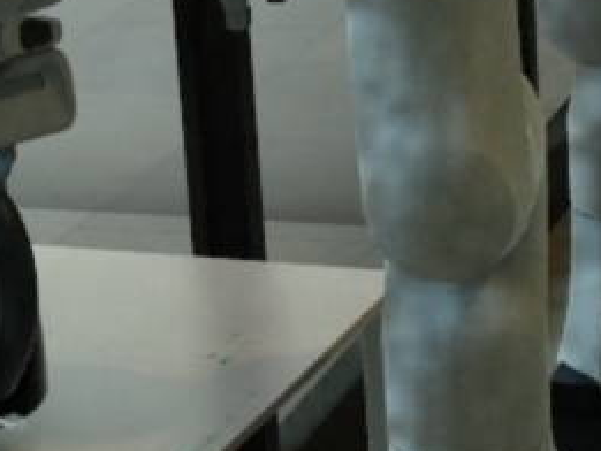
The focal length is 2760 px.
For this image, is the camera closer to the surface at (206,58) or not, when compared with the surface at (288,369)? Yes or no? no
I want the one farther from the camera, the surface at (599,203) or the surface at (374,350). the surface at (374,350)
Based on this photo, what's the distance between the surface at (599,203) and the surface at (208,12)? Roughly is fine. approx. 4ft
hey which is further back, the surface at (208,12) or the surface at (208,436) the surface at (208,12)
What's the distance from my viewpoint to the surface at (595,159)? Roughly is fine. approx. 7ft
